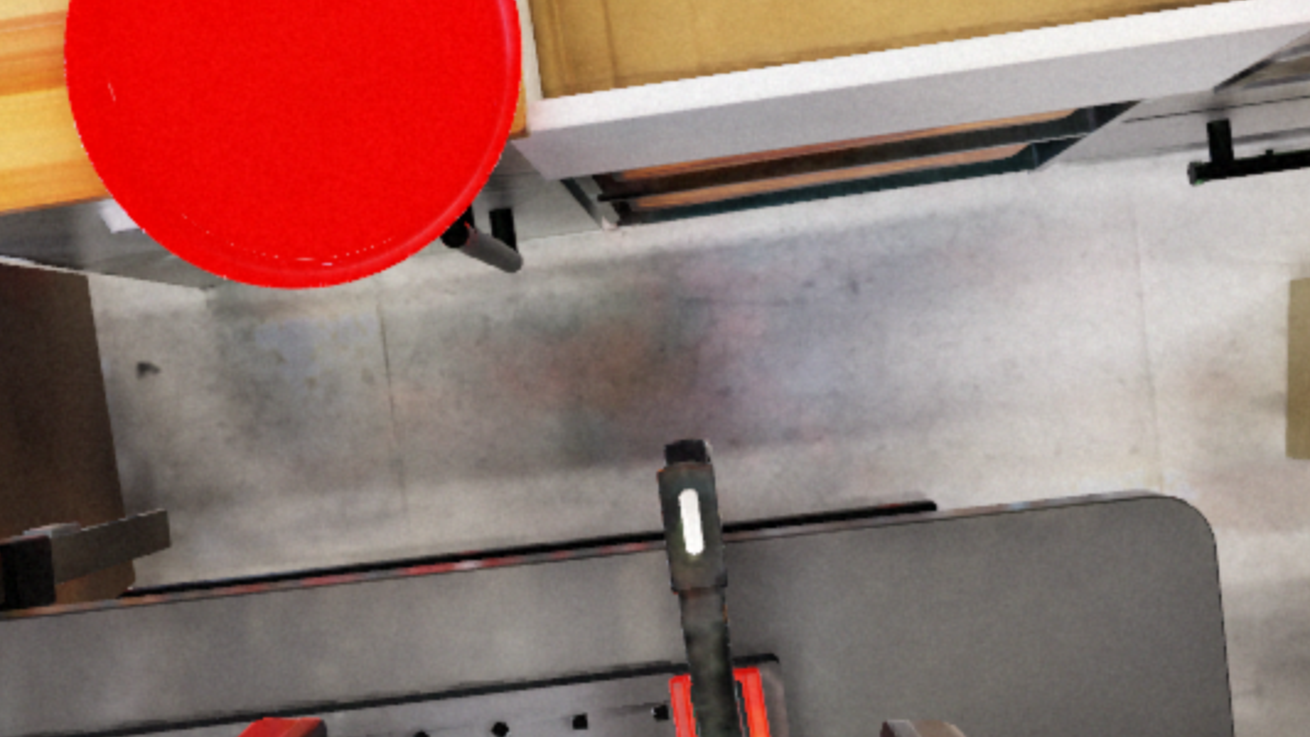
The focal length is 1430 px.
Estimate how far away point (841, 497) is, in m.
1.148
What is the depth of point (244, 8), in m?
0.578
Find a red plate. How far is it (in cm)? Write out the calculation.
Position in the image: (318, 50)
Edge pixels: (64, 76), (521, 76)
Size in pixels = 521 - 64 = 457 px
True size: about 18.2 cm
Depth = focal length * true size / size in pixels = 1430 * 18.2 / 457 = 56.9 cm
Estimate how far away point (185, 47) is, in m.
0.581
